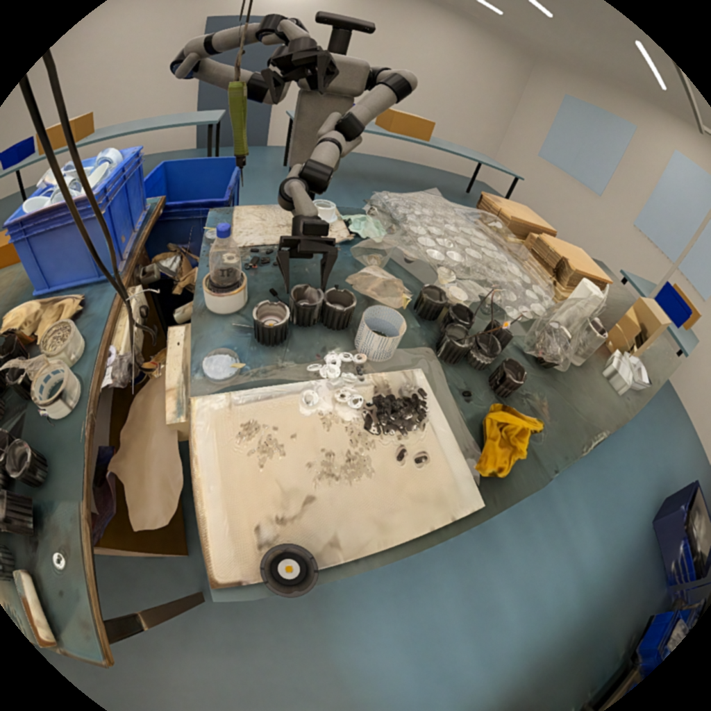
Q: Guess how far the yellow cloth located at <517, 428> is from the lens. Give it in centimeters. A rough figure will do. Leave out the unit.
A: 43
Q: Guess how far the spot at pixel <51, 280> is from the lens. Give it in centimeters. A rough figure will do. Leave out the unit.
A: 43
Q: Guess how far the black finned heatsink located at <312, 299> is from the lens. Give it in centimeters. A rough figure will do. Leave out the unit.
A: 55
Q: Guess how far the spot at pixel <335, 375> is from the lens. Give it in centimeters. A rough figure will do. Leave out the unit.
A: 46
